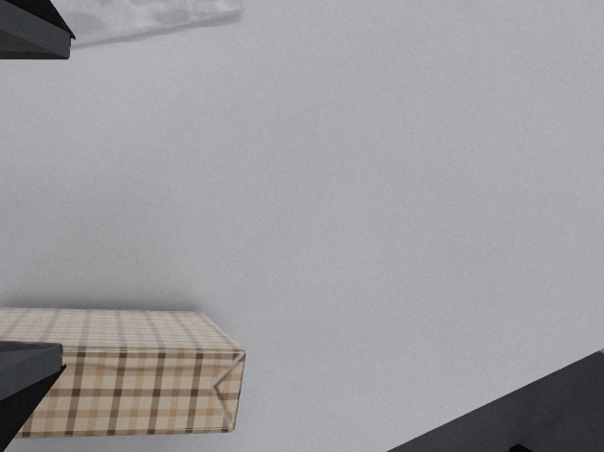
Q1. Report the horizontal and vertical correction that brings the gripper in line with the point at (483,366). (in cm)
A1. 14.4 centimeters right, 10.7 centimeters down

Q2. Give the straight-line distance between the point at (66,286) and the tool tip. (in cm)
A2. 17.9 centimeters

Q3. How far is it, along the gripper's heading, from the fingertips to the point at (483,366) in cm?
A3. 26.0 centimeters

Q4. distance from fingertips to the point at (55,446) in cm?
A4. 21.0 centimeters

